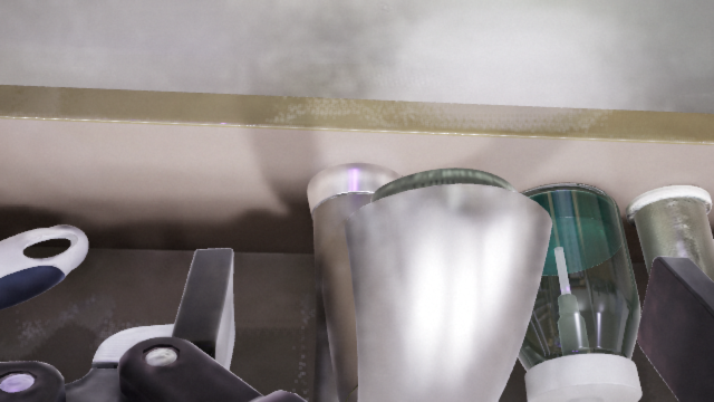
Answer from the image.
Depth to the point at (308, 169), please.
42.2 cm
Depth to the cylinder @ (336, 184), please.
41.4 cm
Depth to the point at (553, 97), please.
43.2 cm
